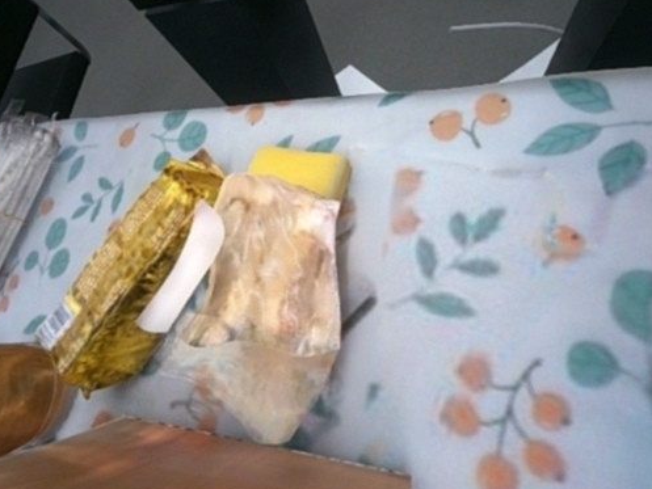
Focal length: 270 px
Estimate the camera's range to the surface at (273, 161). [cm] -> ~19.4 centimeters
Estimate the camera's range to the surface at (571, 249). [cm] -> ~14.0 centimeters
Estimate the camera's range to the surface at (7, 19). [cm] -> ~78.0 centimeters
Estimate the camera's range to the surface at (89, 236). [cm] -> ~28.5 centimeters
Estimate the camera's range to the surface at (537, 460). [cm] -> ~12.1 centimeters
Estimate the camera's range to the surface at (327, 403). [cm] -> ~16.3 centimeters
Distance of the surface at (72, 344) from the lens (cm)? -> ~18.0 centimeters
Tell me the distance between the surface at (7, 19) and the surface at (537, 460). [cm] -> ~131.0 centimeters
